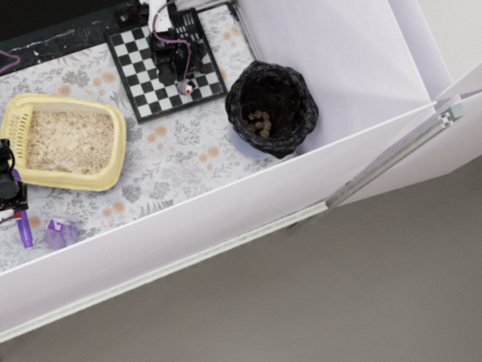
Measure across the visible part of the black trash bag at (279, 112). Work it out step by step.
Actual span ≈ 26.8 cm
Edges: (237, 80), (308, 134)
Span in the image = √((308 − 237)² + (134 − 80)²) = 89 px
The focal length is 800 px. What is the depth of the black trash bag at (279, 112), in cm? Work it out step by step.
Distance = focal length × actual span / span in the image = 800 × 26.8 / 89 = 240.9 cm
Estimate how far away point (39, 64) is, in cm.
255.0
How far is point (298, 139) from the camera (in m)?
2.421
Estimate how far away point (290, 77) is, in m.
2.433
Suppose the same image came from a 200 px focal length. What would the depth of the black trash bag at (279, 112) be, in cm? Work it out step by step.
Distance = focal length × actual span / span in the image = 200 × 26.8 / 89 = 60.2 cm
